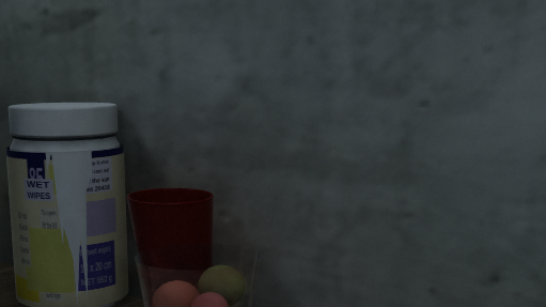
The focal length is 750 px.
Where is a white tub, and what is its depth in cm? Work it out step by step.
Position in the image: (78, 278)
Endpoints: (9, 211), (125, 205)
Apparent size = sqrt((125 - 9)^2 + (211 - 205)^2) = 116 px
Actual size: about 11.5 cm
Distance = focal length * actual size / apparent size = 750 * 11.5 / 116 = 74.4 cm
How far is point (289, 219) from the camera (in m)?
0.662
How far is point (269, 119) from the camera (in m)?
0.656
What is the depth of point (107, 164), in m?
0.733
